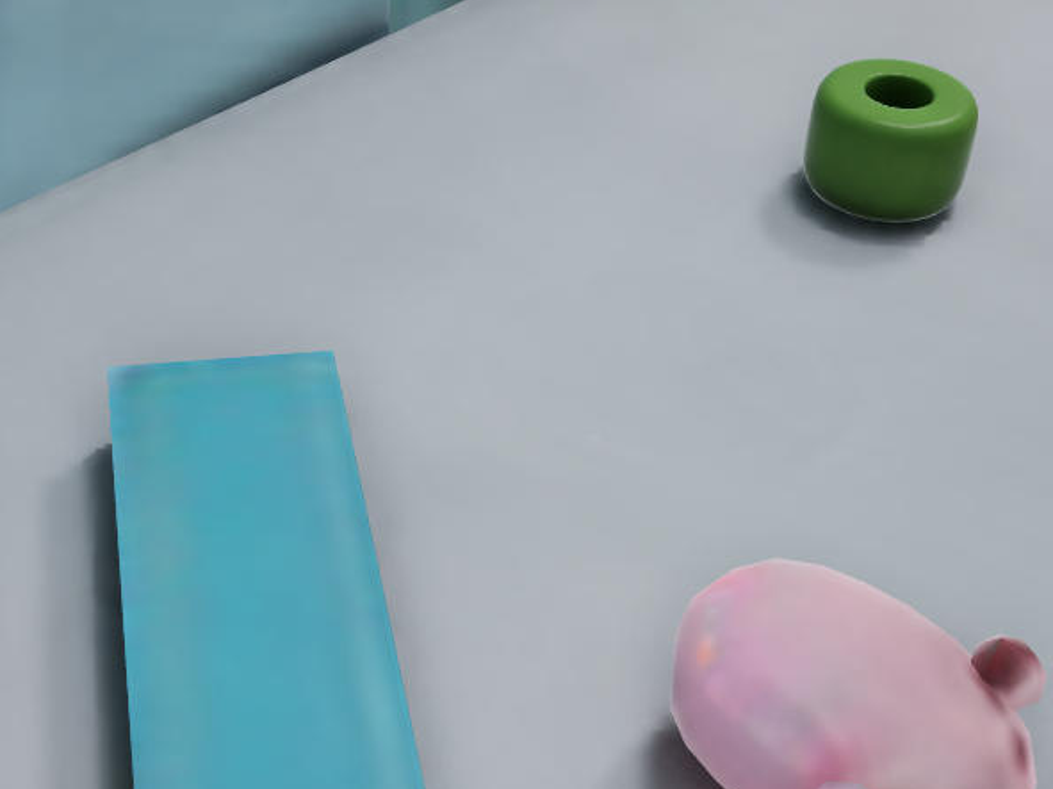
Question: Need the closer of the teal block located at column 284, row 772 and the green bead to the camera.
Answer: The teal block, I think.

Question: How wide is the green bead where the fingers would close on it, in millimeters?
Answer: Looks like 28 millimeters.

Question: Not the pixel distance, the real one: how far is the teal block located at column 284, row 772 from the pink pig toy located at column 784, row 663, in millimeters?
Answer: Best guess: 56 millimeters.

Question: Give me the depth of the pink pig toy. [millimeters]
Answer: I'd estimate 191 millimeters.

